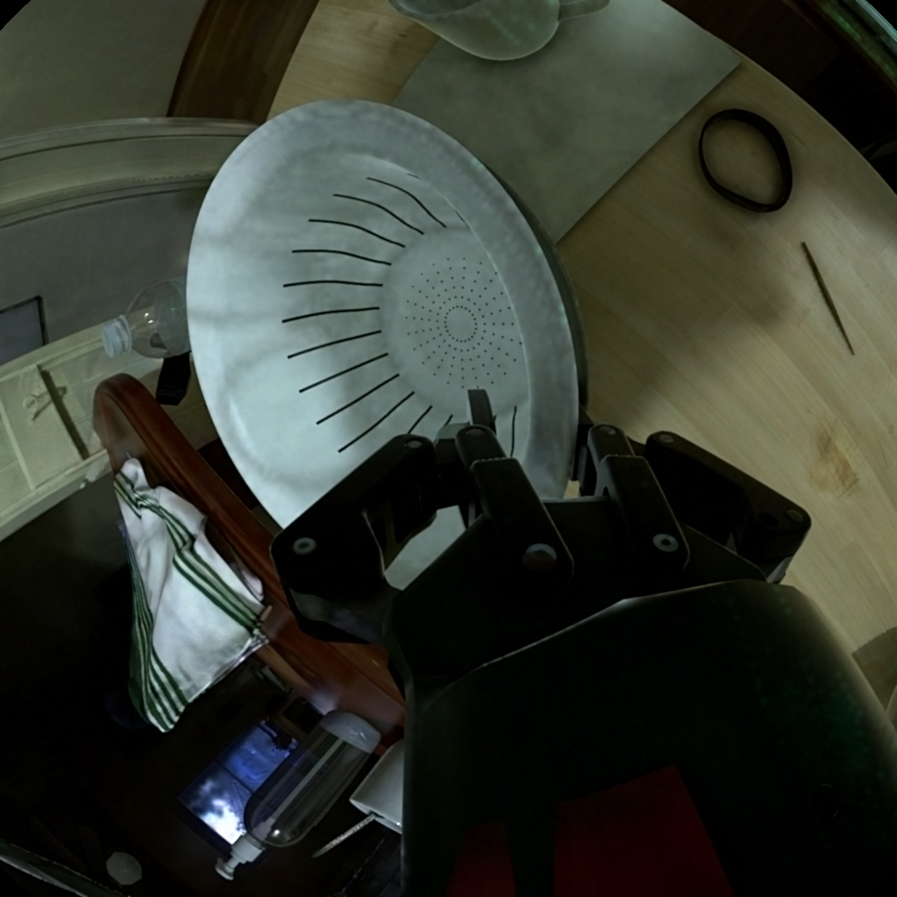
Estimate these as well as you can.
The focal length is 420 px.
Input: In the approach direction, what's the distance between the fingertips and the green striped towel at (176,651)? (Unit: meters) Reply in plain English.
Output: To be level with the green striped towel at (176,651), the gripper must still advance 0.020 m.
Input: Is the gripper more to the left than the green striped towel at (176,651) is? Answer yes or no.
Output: No
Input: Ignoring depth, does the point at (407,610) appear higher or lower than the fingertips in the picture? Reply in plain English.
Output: In the picture, the point at (407,610) appears lower than the fingertips.
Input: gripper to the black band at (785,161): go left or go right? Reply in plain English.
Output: For alignment with the black band at (785,161), the direction of travel is right.
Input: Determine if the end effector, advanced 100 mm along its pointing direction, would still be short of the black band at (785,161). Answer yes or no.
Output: No
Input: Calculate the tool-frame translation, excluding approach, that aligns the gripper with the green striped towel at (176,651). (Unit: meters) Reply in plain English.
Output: Aligning the claw with the green striped towel at (176,651) in the gripper frame takes 0.277 m to the left and 0.239 m down.
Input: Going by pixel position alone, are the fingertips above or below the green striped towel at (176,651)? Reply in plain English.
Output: The fingertips appear above the green striped towel at (176,651) in the camera image.
